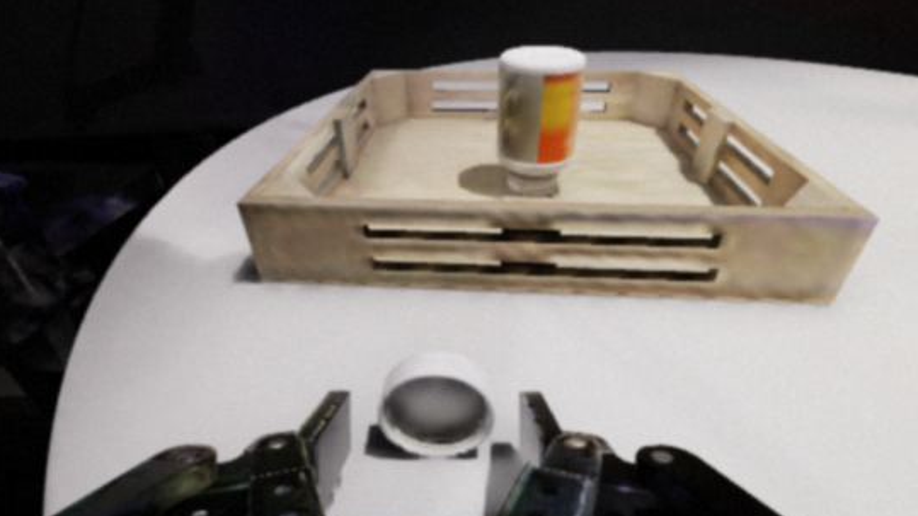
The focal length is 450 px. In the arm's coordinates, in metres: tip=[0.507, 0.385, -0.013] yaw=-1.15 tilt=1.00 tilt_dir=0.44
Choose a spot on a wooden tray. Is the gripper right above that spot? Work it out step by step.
Wooden tray: at (416, 194)
Going straight down, the gripper lands at: (437, 442)
Gap right in the image ≈ -0.023 m
Gap up in the image ≈ 0.194 m
Image right, in the arm's axes = (cos(yaw), sin(yaw)) = (cos(-1.15), sin(-1.15)) = (0.408, -0.913)
Image up, in the arm's axes = (-sin(yaw), cos(yaw)) = (0.913, 0.408)
Move = gap right * image right + gap up * image up = -0.023 * (0.408, -0.913) + 0.194 * (0.913, 0.408) = (0.168, 0.100) m
Goal = tip + move = (0.507, 0.385) + (0.168, 0.100) = (0.675, 0.485) m
Length of the move = sqrt(0.168^2 + 0.100^2) = 0.196 m
Lined up (within 0.02 m)? 0.196 >= 0.02, so no
